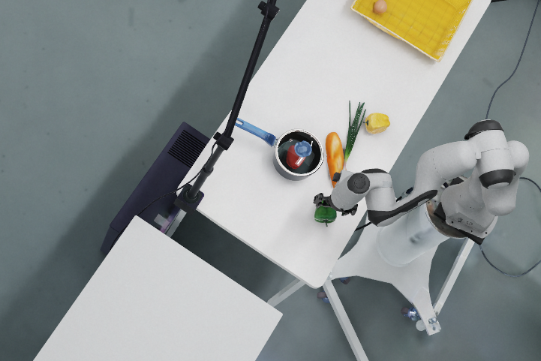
true width of the glass pot lid: 0.6 feet
the black pot at (x=244, y=126) distance to camera: 12.5 feet
direct distance the glass pot lid at (x=302, y=151)–the black pot at (x=244, y=126): 0.7 feet
